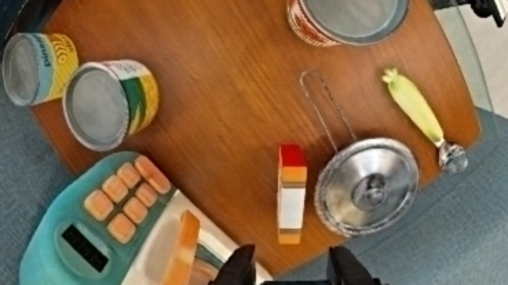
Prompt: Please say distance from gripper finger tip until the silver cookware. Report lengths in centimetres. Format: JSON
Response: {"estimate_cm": 9.6}

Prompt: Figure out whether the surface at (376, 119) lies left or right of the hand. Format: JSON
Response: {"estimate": "right"}

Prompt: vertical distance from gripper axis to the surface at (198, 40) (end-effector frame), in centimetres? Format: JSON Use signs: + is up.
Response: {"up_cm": 14.9}

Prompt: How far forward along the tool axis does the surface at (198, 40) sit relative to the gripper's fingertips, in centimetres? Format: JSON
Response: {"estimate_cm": 6.7}

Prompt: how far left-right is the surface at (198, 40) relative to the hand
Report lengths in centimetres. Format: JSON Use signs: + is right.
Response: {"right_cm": -7.6}

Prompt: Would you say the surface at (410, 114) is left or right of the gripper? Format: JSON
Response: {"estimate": "right"}

